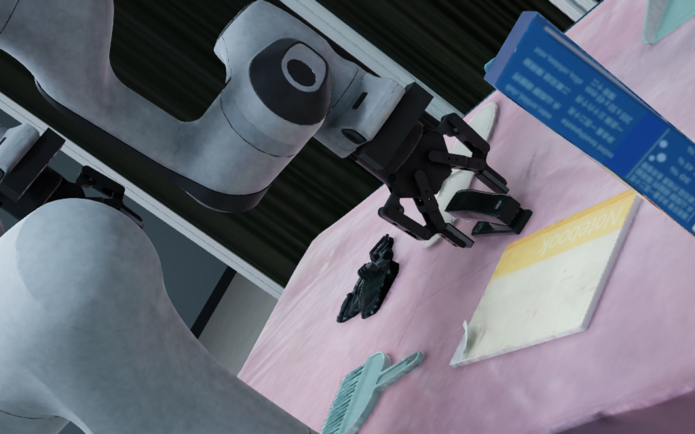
Prompt: camera to the black stapler near (495, 211) distance pls
[cm]
Response: 108.9 cm.

Prompt: The thin booklet near (541, 273) vs the blue box near (595, 116), which is nearer the lens?
Response: The blue box.

Prompt: Is the green small brush near (367, 376) less than 70 cm out from the lens?
Response: No.

Prompt: Measured from the camera, is the spot at pixel (565, 91) farther than the spot at pixel (294, 142)?
Response: No.

Prompt: The spot at pixel (270, 149) — depth? [cm]
Response: 98.9 cm.

